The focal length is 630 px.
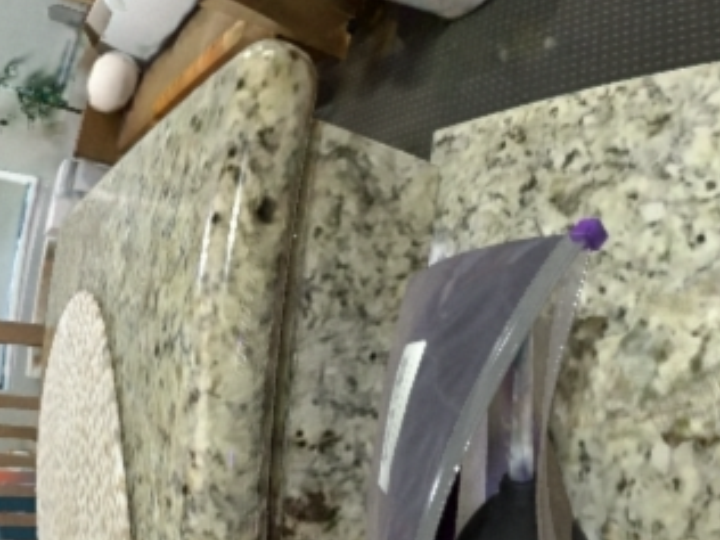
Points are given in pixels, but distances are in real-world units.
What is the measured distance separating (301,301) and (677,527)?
0.174 metres

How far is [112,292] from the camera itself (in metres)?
0.369

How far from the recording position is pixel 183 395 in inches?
9.53

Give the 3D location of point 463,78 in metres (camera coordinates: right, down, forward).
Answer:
(0.262, -0.528, 1.674)

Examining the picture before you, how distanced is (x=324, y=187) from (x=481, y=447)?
0.130 m

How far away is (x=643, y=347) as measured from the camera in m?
0.209

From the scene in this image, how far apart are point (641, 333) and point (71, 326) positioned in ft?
1.313

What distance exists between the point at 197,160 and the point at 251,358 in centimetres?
9.5

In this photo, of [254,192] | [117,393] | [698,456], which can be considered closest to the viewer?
[698,456]

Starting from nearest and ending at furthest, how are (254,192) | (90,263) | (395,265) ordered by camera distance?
1. (254,192)
2. (395,265)
3. (90,263)

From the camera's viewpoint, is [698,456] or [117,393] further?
[117,393]

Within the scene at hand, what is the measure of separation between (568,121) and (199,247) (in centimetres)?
16.2

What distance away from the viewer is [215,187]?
25.1 centimetres

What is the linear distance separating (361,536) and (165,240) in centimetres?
16.6

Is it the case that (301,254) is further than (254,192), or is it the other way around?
(301,254)

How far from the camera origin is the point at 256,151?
0.250 metres

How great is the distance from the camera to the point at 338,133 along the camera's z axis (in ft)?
0.939

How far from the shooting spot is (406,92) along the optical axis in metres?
1.875

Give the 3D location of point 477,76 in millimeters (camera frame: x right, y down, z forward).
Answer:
(291, -523, 1630)

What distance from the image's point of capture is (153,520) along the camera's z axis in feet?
0.850

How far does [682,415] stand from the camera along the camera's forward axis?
191mm

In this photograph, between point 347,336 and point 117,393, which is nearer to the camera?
point 347,336

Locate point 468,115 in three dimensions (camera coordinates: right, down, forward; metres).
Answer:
(0.269, -0.411, 1.625)
